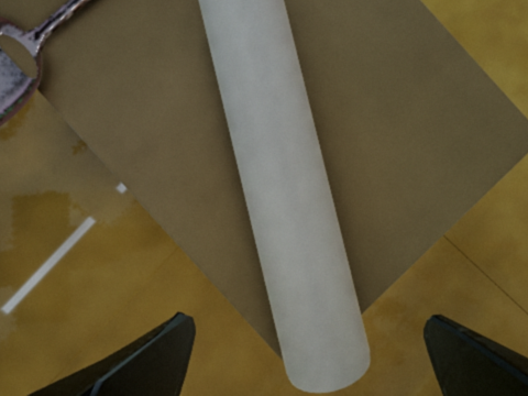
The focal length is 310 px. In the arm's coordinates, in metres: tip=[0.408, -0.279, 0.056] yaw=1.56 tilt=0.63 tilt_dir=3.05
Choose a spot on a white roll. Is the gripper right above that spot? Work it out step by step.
White roll: pixel (311, 338)
Spot straight below the gripper: (294, 260)
Offset right in the image ≈ 0.012 m
Offset up in the image ≈ -0.049 m
Image right, in the arm's axes = (cos(yaw), sin(yaw)) = (cos(1.56), sin(1.56)) = (0.011, 1.000)
Image up, in the arm's axes = (-sin(yaw), cos(yaw)) = (-1.000, 0.011)
Move = offset right × image right + offset up × image up = 0.012 × (0.011, 1.000) + (-0.049) × (-1.000, 0.011) = (0.049, 0.011) m
New position = tip + move = (0.408, -0.279) + (0.049, 0.011) = (0.457, -0.268) m
Length of the move = √(0.049² + 0.011²) = 0.050 m
Lined up (within 0.02 m)? 0.050 ≥ 0.02, so no
